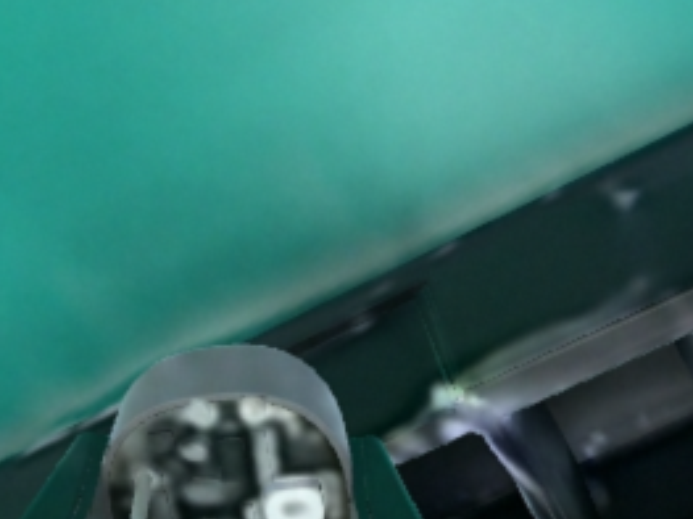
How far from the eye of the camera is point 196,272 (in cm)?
20.0

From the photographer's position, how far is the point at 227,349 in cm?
12.1

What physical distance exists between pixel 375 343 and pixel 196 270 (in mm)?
33

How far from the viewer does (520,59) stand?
18.6 centimetres

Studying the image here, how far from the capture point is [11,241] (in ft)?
0.642

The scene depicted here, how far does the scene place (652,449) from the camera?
195 mm

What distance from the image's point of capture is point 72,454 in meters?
0.118

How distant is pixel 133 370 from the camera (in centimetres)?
20.8

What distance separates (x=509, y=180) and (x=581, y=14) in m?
0.028

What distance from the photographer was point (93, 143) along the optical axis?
189 mm

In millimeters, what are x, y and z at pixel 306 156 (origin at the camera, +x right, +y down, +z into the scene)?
(-6, -16, 192)

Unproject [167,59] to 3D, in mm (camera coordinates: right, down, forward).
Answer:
(-27, -30, 183)

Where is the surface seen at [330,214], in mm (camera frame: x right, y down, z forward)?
(-3, -7, 196)

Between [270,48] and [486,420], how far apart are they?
6.3 cm

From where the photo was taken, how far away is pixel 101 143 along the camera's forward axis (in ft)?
0.620

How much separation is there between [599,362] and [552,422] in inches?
1.31
